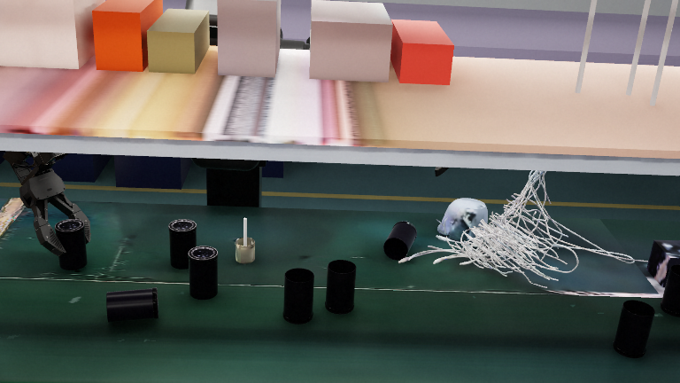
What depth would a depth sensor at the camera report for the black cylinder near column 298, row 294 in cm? 156 centimeters
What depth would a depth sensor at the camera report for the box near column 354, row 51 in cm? 134 centimeters
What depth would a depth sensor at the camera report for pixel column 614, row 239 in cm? 203 centimeters
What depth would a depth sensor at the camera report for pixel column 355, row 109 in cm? 121 centimeters
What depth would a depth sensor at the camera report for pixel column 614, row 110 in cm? 128 centimeters
